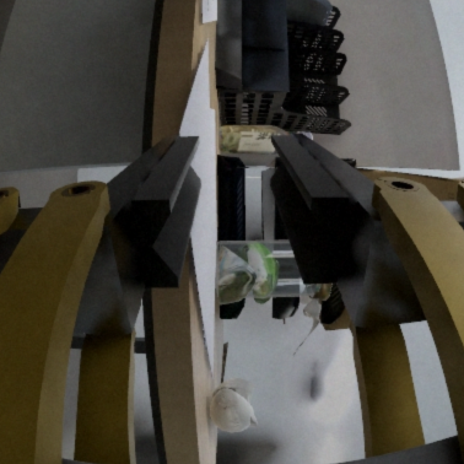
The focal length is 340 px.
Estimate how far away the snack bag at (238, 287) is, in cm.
54.9
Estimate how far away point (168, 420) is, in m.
0.21
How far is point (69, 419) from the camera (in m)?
1.24
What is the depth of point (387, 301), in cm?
5.9
